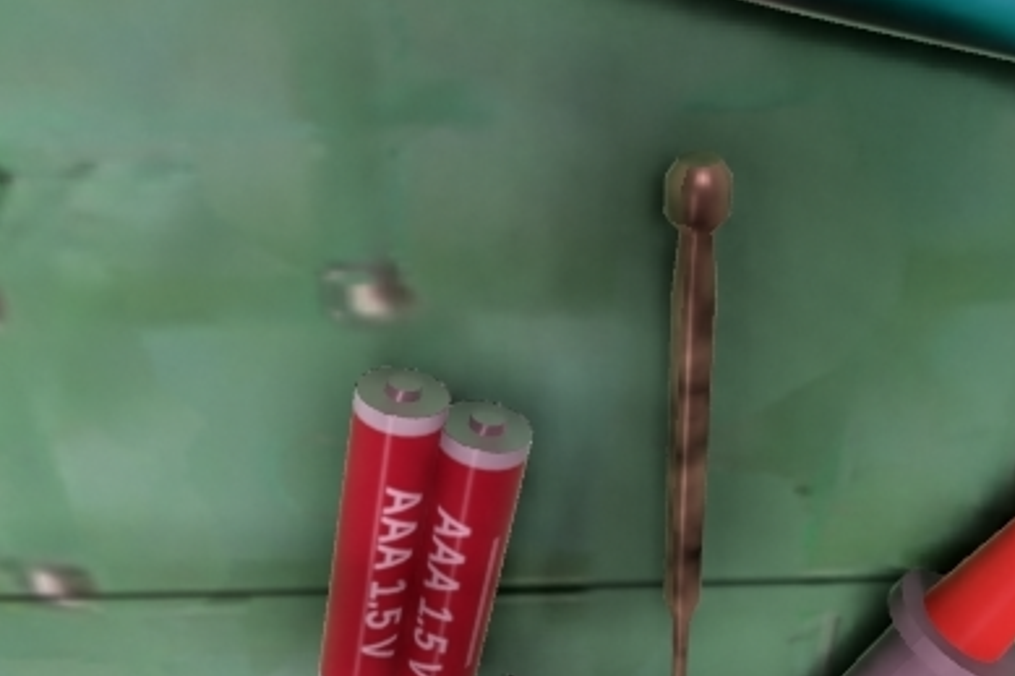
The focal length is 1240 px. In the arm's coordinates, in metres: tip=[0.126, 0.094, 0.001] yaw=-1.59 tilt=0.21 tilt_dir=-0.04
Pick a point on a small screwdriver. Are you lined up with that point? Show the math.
Small screwdriver: pixel (687, 194)
Where the gripper would land: (536, 590)
Error right in the picture ≈ 0.012 m
Error up in the picture ≈ 0.053 m
Picture right, in the arm's axes = (cos(yaw), sin(yaw)) = (cos(-1.59), sin(-1.59)) = (-0.019, -1.000)
Picture up, in the arm's axes = (-sin(yaw), cos(yaw)) = (1.000, -0.019)
Move = error right × picture right + error up × picture up = 0.012 × (-0.019, -1.000) + 0.053 × (1.000, -0.019) = (0.053, -0.013) m
Target = tip + move = (0.126, 0.094) + (0.053, -0.013) = (0.179, 0.081) m
Distance to move = √(0.053² + (-0.013)²) = 0.055 m
Lined up (within 0.02 m)? 0.055 ≥ 0.02, so no
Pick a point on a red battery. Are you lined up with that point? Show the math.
Red battery: pixel (455, 617)
Where the gripper would land: (536, 590)
Error right in the picture ≈ -0.010 m
Error up in the picture ≈ 0.004 m
Picture right, in the arm's axes = (cos(yaw), sin(yaw)) = (cos(-1.59), sin(-1.59)) = (-0.019, -1.000)
Picture up, in the arm's axes = (-sin(yaw), cos(yaw)) = (1.000, -0.019)
Move = error right × picture right + error up × picture up = -0.010 × (-0.019, -1.000) + 0.004 × (1.000, -0.019) = (0.004, 0.010) m
Target = tip + move = (0.126, 0.094) + (0.004, 0.010) = (0.130, 0.104) m
Distance to move = √(0.004² + 0.010²) = 0.011 m
Lined up (within 0.02 m)? 0.011 < 0.02, so yes
